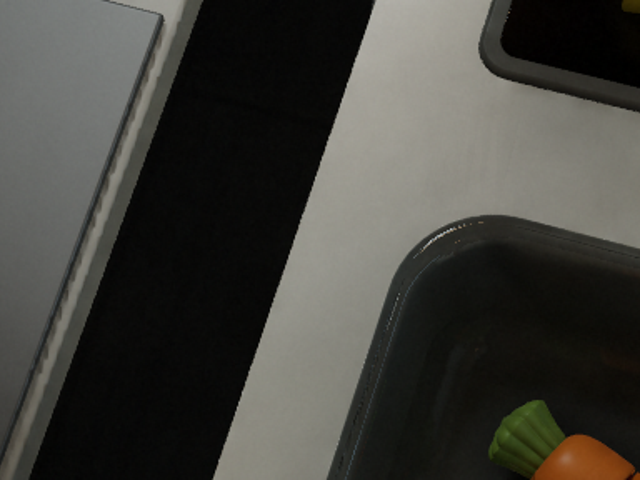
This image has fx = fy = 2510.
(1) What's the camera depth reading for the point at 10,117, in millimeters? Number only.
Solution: 1093
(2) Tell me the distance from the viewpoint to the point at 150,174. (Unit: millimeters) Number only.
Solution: 1553
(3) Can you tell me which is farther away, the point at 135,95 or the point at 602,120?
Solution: point at 135,95
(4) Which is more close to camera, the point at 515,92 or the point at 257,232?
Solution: point at 515,92
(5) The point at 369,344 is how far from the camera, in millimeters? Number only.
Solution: 915
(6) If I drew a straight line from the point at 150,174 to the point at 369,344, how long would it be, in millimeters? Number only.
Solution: 655
